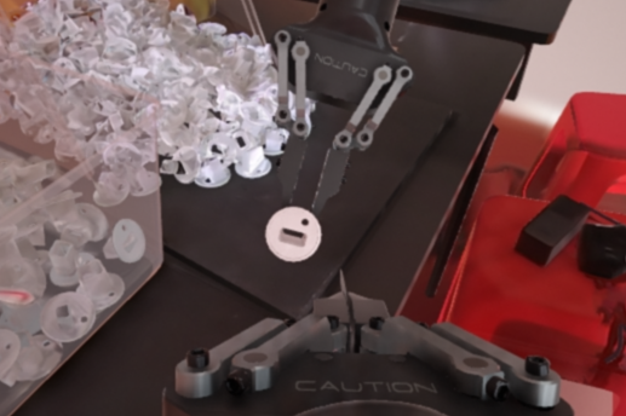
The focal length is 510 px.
Aligning the fingers with the white plastic flanged disc at (292, 253), as seen in the wrist camera, takes a vertical move of 0.3 cm up.
In the plane normal to the approach direction, the tool must move to align with the white flanged disc at (222, 175) by 10.3 cm to the left and 4.0 cm up.
The TCP must translate sideways to align with the white plastic flanged disc at (292, 253), by 2.9 cm to the left.
The range from the camera to the white plastic flanged disc at (292, 253) is 31.5 cm.
Seen from the camera, the white flanged disc at (222, 175) lies at a depth of 47.0 cm.
